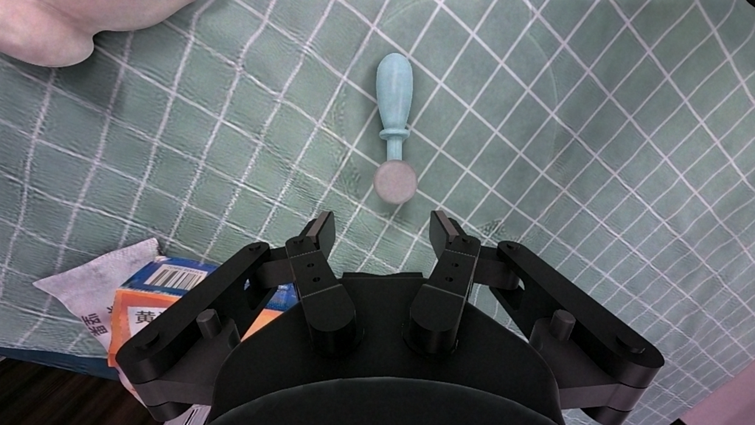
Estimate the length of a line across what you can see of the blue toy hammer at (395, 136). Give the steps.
Real span ≈ 12.4 cm
Edge pixels: (395, 53), (395, 204)
Span in pixels = 204 - 53 = 151 px
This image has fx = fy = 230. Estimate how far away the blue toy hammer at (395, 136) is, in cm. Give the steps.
Distance from the camera = focal length · real span / span in pixels = 230 · 12.4 / 151 = 18.9 cm
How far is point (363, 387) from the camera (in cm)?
2.7
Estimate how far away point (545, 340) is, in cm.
6.7
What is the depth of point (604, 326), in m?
0.063
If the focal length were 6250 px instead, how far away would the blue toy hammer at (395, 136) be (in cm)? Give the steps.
Distance from the camera = focal length · real span / span in pixels = 6250 · 12.4 / 151 = 513.2 cm
